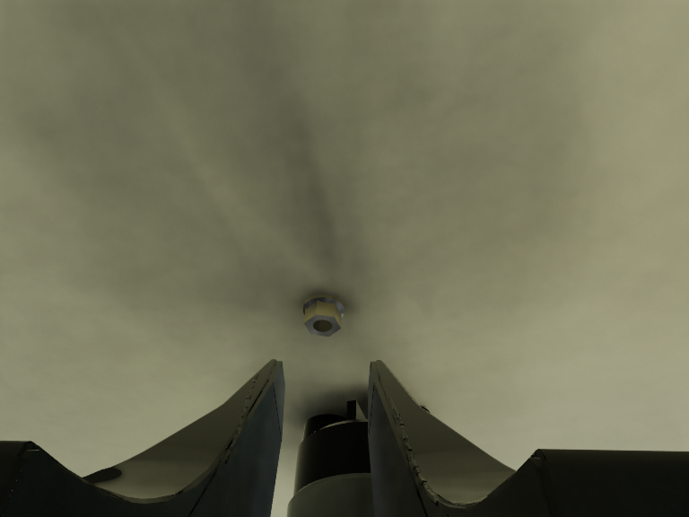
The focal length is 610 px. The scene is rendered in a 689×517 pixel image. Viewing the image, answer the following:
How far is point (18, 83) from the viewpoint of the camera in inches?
4.74

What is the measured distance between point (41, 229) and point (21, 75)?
42 mm

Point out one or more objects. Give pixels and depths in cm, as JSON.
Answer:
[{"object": "flange nut", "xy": [330, 311], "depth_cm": 16.1}]

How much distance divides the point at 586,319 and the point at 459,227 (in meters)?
0.052

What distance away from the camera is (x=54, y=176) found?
137 mm

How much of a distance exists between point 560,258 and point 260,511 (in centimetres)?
9.1

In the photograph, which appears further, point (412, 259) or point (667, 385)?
point (667, 385)

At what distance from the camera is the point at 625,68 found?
0.379 ft

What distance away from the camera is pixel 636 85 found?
0.118 m

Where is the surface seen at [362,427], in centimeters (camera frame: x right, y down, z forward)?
(0.5, 5.0, 18.2)

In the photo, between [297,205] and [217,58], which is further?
[297,205]

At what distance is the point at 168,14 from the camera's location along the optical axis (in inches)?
4.33

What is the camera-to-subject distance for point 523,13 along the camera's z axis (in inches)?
4.27

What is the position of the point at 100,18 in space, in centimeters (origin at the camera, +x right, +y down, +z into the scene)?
(-4.4, -4.3, 11.1)

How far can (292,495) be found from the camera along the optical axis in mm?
254

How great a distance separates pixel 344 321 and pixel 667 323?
0.089 meters

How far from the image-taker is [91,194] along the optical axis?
0.140 m
